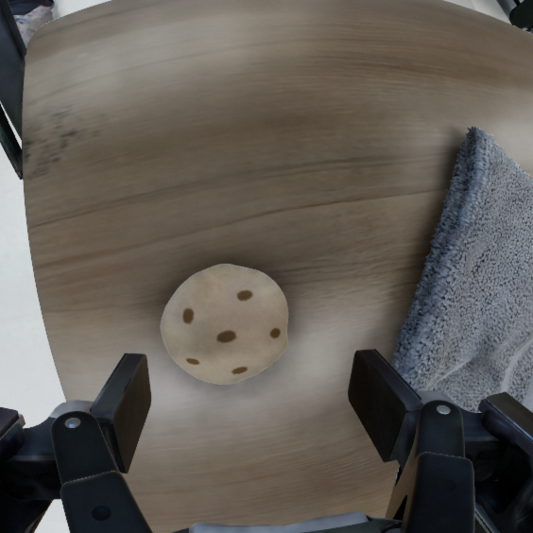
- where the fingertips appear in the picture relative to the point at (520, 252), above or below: Below
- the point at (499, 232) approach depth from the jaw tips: 3 centimeters
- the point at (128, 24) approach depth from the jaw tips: 7 centimeters
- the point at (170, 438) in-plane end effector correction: Left: 4 centimeters; down: 6 centimeters
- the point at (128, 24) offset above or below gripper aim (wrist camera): Up: 18 centimeters
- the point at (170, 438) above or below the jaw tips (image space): Below
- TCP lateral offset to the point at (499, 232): Right: 15 centimeters
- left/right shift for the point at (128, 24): Left: 7 centimeters
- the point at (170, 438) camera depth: 15 centimeters
